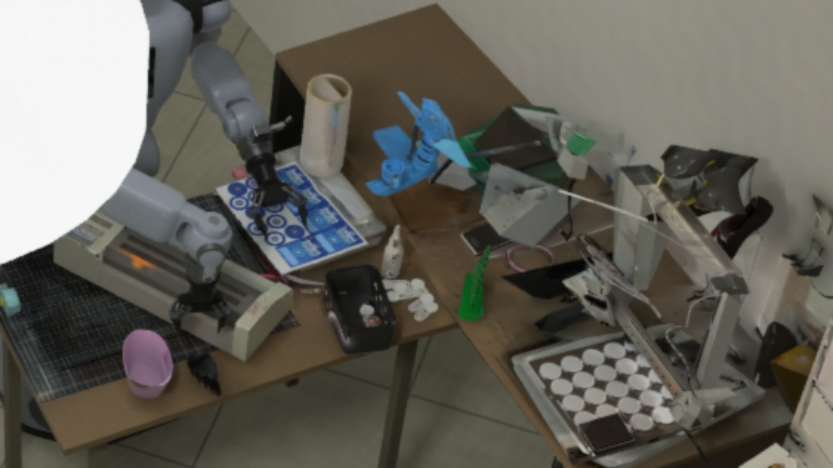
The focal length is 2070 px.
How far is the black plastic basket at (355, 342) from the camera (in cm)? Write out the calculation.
Actual size ≈ 19.8 cm
Edge pixels: (345, 268), (373, 352)
Apparent size = sqrt((373 - 345)^2 + (352 - 268)^2) = 89 px
Depth = focal length * actual size / apparent size = 2070 * 19.8 / 89 = 460.5 cm
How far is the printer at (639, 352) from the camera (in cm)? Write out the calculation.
Actual size ≈ 60.2 cm
Edge pixels: (639, 166), (639, 462)
Apparent size = 462 - 166 = 296 px
Depth = focal length * actual size / apparent size = 2070 * 60.2 / 296 = 421.0 cm
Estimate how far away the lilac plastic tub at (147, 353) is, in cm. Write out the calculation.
Actual size ≈ 14.9 cm
Edge pixels: (147, 330), (147, 398)
Apparent size = 398 - 330 = 68 px
Depth = focal length * actual size / apparent size = 2070 * 14.9 / 68 = 453.6 cm
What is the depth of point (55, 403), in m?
4.262
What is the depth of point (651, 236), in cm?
433.0
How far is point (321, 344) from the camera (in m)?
4.435
